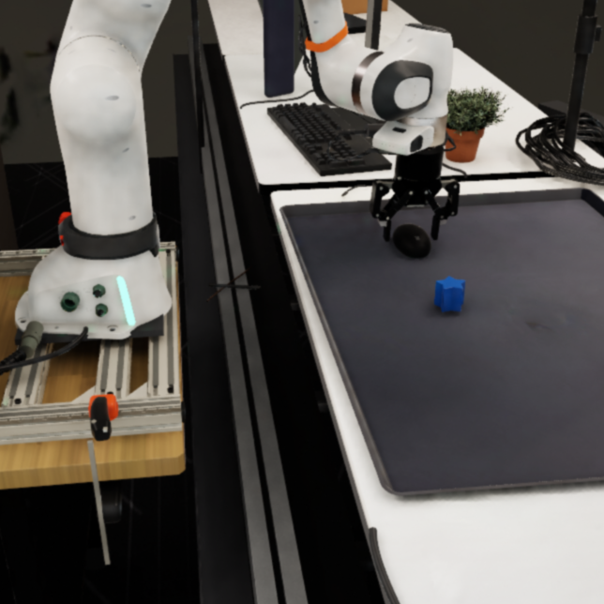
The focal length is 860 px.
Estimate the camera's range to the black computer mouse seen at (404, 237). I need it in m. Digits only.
1.45

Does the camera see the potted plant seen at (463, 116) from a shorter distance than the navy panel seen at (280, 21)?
Yes.

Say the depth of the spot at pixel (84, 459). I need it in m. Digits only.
1.03

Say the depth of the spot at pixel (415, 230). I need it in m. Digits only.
1.47

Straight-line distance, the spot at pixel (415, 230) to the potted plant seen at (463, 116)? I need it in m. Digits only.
0.40

